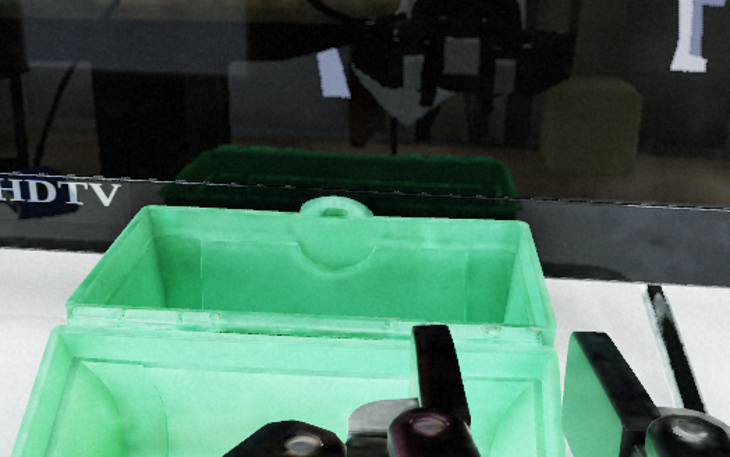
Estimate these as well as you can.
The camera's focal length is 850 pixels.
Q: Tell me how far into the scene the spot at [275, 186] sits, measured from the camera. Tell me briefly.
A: 12.2 inches, roughly.
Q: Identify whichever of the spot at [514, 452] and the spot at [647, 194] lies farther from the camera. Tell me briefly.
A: The spot at [647, 194], it's more distant.
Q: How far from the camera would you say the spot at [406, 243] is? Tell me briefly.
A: Somewhere near 12.0 inches.
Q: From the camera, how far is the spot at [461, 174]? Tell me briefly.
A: Depth: 12.0 inches.
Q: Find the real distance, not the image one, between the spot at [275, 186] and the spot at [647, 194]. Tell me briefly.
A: It comes to 5.3 inches.
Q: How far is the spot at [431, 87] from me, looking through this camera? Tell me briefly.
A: That's 11.6 inches.
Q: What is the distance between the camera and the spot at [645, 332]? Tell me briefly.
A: 14.0 inches, roughly.
